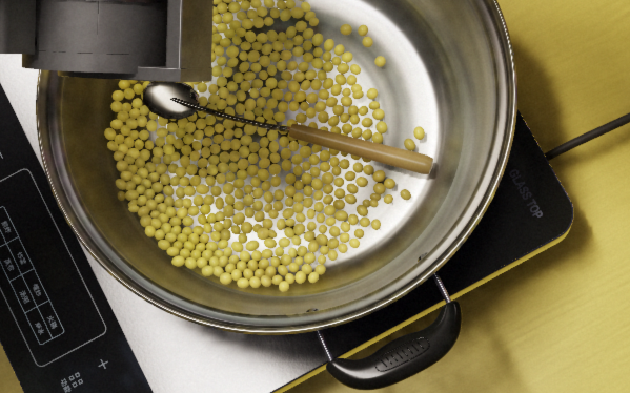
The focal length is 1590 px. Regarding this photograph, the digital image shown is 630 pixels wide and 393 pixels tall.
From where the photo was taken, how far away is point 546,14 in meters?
1.065

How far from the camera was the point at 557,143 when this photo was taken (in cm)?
104.7

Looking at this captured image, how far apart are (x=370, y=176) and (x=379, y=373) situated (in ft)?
0.498

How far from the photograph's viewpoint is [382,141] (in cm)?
99.6

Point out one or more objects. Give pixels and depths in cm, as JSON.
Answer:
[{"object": "silver steel pot", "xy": [442, 16], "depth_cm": 98.9}]

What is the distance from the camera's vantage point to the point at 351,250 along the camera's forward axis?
38.94 inches

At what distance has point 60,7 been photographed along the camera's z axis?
2.563 ft

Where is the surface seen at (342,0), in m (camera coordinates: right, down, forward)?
(0.018, -0.126, 1.021)

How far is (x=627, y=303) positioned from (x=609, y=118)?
0.123 meters

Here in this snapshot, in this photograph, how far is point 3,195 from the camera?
40.09 inches

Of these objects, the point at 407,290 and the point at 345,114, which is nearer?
the point at 407,290

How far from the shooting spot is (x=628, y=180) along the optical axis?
103.8 centimetres

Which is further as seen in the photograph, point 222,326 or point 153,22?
point 222,326

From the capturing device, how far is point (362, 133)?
997mm

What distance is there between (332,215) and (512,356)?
15.0cm

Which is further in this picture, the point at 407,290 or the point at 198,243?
the point at 198,243

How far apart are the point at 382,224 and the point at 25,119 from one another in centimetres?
23.9

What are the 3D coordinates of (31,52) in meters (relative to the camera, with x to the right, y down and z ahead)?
(-0.139, -0.071, 0.787)
